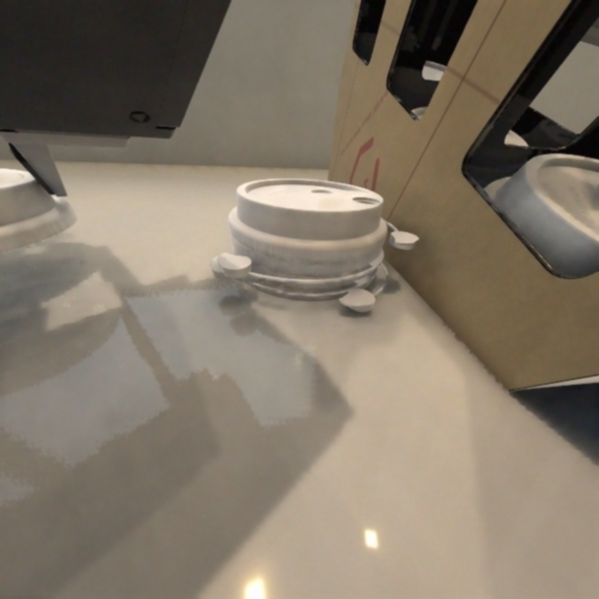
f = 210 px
Give the depth of the surface at (269, 81) relative to the camera. I need it in cm. Round it.

42 centimeters

For this image, is the surface at (7, 457) less than 12 centimeters away from the camera?

yes

Tell me the distance between the surface at (269, 81) and the surface at (7, 457). I need it in cm. Round it.

60 centimeters

I want to know how far the surface at (358, 142) is from the camera. I need it in cm. Round it.

18 centimeters

